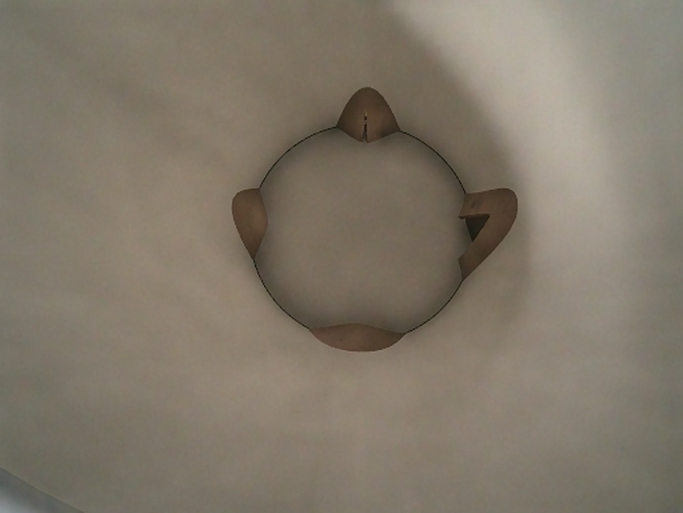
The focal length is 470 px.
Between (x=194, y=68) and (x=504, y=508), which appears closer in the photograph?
(x=504, y=508)

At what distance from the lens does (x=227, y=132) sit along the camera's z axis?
10.3cm

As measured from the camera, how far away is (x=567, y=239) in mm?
78

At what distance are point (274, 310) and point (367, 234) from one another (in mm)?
33

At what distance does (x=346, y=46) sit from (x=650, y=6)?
0.059 metres

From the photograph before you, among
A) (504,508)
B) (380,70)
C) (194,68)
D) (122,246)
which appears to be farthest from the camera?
(380,70)

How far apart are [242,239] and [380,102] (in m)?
0.050

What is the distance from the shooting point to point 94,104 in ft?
0.206

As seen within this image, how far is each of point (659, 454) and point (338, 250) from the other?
0.100 metres

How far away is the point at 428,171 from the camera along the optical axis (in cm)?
13.0

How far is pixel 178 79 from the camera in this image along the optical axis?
0.267 feet

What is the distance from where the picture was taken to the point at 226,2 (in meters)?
0.081

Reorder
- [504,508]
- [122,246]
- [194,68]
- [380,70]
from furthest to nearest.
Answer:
[380,70], [194,68], [122,246], [504,508]

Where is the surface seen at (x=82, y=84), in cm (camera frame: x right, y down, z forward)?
(-3.3, -2.2, 6.1)

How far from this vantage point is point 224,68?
0.299 feet

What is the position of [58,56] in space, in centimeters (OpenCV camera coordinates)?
(-3.4, -2.4, 5.6)

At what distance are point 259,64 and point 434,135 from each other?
0.167 feet

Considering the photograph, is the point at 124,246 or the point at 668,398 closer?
the point at 668,398

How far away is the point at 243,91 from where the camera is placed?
100mm

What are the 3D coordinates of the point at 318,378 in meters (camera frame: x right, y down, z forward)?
(-0.003, 0.017, 0.065)

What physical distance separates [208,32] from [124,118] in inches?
0.95

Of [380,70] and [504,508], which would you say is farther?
[380,70]

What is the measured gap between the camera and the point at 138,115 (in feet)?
0.240
